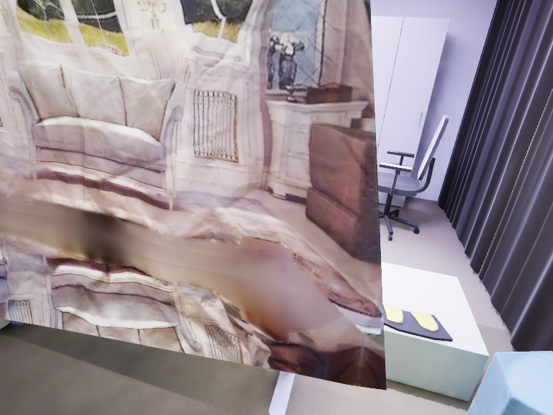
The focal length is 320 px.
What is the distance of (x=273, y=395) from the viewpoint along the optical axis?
1.457 m

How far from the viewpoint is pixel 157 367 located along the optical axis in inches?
62.33

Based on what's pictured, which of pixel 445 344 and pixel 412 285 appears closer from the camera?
pixel 445 344

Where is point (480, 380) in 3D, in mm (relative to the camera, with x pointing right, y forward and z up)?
(1046, 1649, -883)

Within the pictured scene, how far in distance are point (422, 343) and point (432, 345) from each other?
0.141 ft

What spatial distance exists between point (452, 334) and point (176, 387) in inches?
51.78

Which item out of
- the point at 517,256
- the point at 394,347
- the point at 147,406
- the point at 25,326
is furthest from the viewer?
the point at 517,256

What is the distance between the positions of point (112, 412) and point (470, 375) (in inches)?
62.64

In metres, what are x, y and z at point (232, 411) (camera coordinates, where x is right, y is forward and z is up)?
(-0.194, 1.407, -0.892)

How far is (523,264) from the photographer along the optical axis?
190.5 cm

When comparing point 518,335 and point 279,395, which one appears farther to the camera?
point 518,335

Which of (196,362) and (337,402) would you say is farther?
(196,362)

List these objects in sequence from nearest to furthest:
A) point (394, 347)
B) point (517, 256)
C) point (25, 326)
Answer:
point (394, 347), point (25, 326), point (517, 256)

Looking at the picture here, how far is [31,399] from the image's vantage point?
54.84 inches

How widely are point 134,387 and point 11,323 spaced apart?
0.839m

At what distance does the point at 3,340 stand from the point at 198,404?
43.41 inches

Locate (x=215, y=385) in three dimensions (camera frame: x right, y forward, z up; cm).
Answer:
(-28.6, 151.4, -83.8)

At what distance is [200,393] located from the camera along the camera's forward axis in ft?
4.842

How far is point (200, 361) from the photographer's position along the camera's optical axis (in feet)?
5.353

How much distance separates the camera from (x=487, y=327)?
6.589 feet

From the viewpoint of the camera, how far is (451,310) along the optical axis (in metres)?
1.672

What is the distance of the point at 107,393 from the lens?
4.728 ft

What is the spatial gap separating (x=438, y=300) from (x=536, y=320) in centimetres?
49.5
